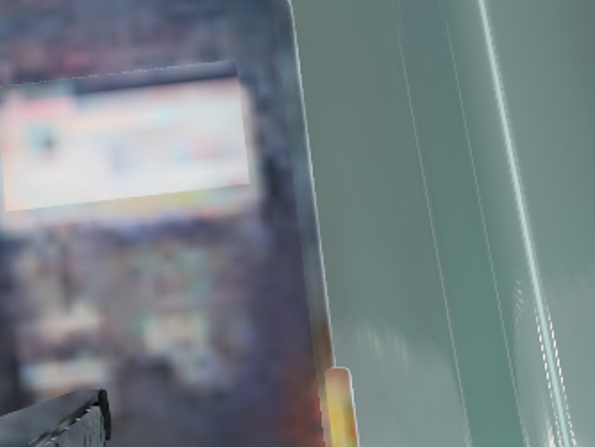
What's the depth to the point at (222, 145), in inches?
approx. 5.2in
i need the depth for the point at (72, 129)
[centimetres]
approx. 13.2cm
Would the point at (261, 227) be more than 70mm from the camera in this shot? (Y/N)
Y
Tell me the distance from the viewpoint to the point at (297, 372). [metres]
approx. 0.126m
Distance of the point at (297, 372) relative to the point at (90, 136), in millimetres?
approx. 39mm
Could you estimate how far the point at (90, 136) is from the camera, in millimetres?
approx. 132mm
